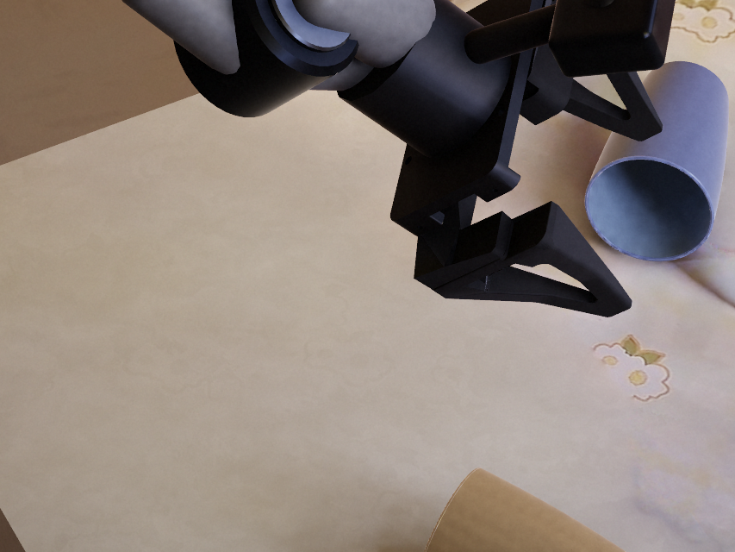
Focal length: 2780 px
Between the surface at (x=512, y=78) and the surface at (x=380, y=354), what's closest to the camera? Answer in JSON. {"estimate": "surface at (x=512, y=78)"}
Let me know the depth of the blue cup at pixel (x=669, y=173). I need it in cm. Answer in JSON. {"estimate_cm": 156}
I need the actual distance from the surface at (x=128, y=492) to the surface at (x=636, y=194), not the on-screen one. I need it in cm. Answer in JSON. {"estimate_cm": 34}
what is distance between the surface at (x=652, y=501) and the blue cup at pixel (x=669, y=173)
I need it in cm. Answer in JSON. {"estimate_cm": 24}
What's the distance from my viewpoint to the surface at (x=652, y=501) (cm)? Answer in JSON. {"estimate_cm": 139}
